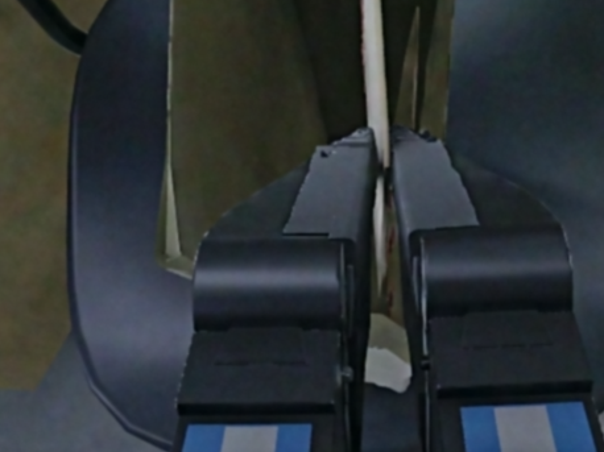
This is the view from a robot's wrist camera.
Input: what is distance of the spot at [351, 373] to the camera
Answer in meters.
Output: Looks like 0.094m.
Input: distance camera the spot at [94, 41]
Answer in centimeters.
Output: About 69.5cm.
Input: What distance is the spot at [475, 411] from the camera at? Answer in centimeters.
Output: 8.4cm from the camera.
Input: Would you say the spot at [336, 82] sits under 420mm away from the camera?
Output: No.
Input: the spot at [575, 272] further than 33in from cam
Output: No.
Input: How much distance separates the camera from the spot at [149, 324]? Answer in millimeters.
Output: 641mm.
